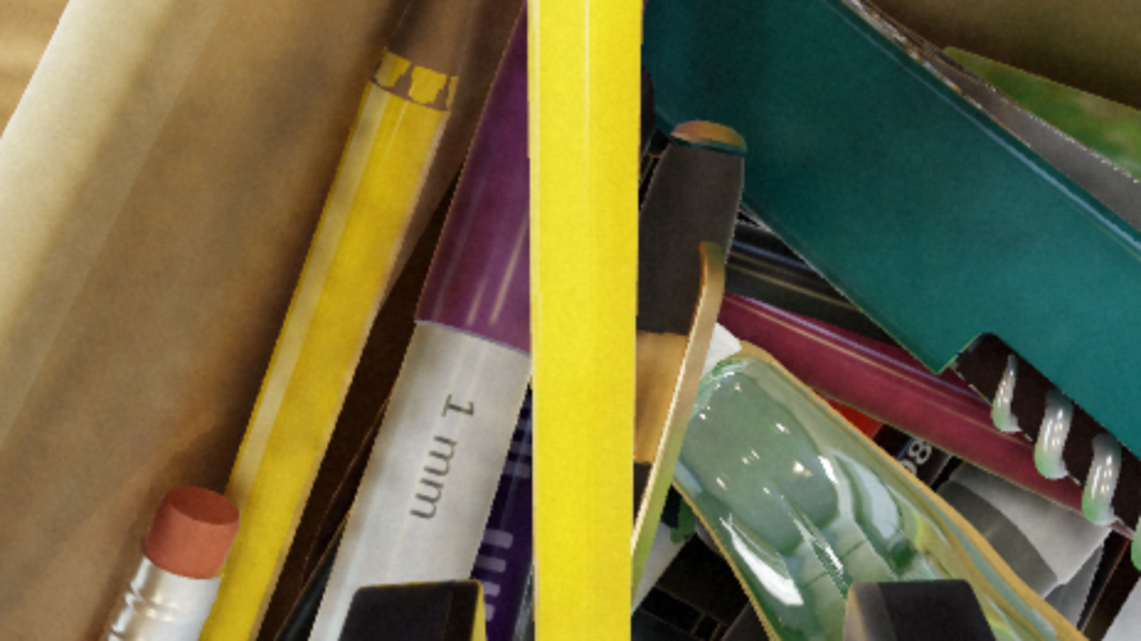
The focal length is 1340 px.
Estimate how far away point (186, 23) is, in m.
0.073
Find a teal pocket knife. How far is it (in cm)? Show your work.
Pixel: (1095, 341)
Endpoints: (928, 367), (1116, 163)
Size in the image = sqrt((1116 - 928)**2 + (367 - 163)**2) = 277 px
True size ~ 2.4 cm
Distance = focal length * true size / size in the image = 1340 * 2.4 / 277 = 11.6 cm
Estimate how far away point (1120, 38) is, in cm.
13.0
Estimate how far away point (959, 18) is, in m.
0.143
